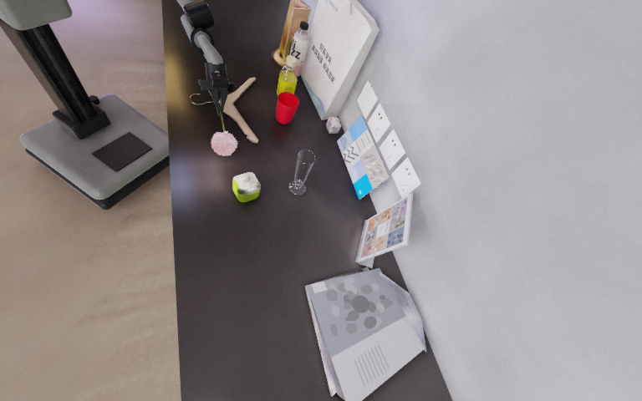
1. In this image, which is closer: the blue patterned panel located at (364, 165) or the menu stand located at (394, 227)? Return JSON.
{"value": "menu stand"}
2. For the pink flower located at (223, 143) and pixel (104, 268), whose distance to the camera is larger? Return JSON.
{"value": "pixel (104, 268)"}
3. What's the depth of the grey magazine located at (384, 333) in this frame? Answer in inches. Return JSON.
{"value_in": 27.0}
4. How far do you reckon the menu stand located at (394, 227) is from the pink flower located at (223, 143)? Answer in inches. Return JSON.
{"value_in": 20.4}
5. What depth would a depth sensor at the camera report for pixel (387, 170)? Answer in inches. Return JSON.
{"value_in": 32.0}
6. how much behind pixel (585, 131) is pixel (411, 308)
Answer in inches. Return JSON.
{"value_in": 14.2}
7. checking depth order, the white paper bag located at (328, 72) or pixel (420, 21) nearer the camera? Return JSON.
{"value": "pixel (420, 21)"}
